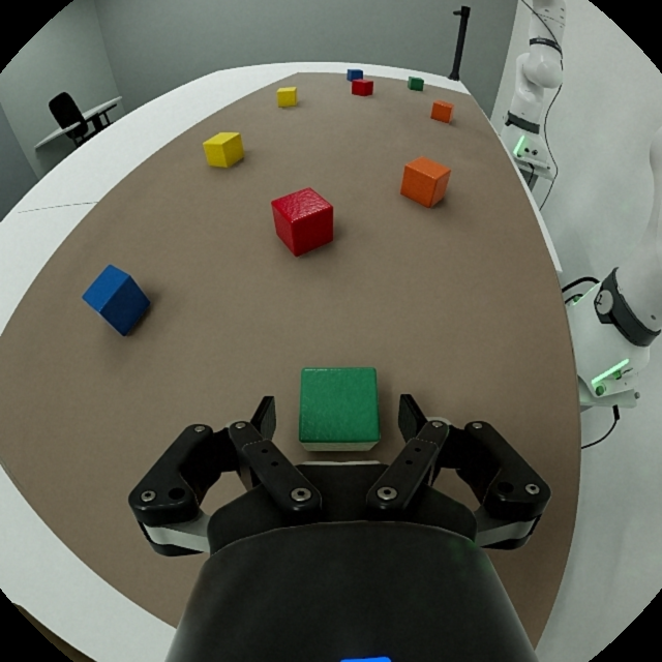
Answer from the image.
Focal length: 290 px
Give me the depth of the orange block at (427, 191). (Unit: inches) Digits only.
Answer: 13.0
i need the depth for the point at (164, 244)
(Unit: inches) Digits only.
Answer: 12.6
In terms of depth, which comes first from the camera: the green block at (350, 421) or the point at (448, 374)?
Answer: green block at (350, 421)
depth from camera for the blue block at (121, 309)
(Unit: inches) Digits only.
Answer: 9.2
